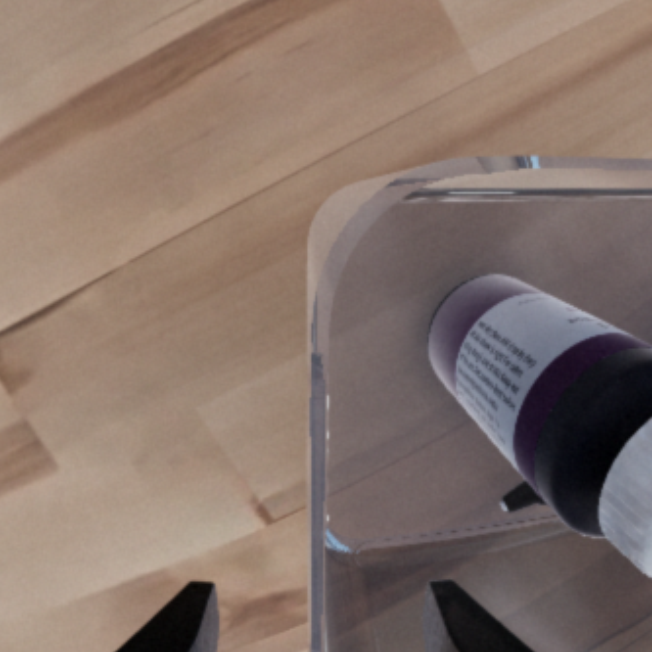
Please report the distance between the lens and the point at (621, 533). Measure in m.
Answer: About 0.080 m
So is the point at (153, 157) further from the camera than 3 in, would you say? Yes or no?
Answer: Yes
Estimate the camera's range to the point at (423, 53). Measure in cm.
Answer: About 14.4 cm
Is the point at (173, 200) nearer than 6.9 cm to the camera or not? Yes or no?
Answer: No
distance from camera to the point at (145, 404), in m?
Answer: About 0.162 m
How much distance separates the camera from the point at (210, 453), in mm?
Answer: About 168 mm
